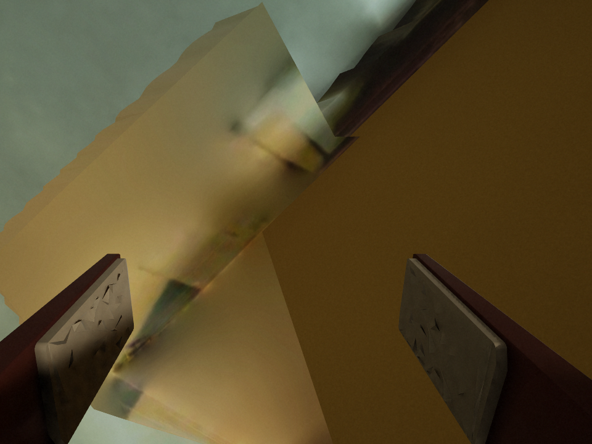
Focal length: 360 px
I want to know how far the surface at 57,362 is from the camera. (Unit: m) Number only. 0.060
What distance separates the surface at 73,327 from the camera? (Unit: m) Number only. 0.066
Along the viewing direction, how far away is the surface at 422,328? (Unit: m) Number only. 0.092
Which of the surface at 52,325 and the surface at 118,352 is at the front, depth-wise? surface at 52,325
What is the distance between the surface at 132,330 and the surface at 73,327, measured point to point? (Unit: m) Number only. 0.034
